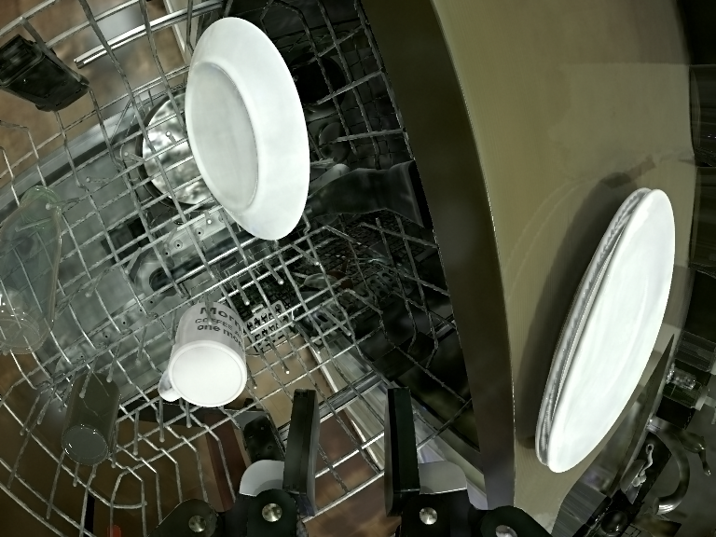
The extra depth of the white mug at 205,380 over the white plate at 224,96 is 8.5 centimeters.
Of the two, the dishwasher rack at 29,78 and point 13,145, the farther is point 13,145.
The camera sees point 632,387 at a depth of 23.1 centimeters.
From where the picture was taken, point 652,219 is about 17.2 centimeters away.
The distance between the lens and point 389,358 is 49.2 centimeters.
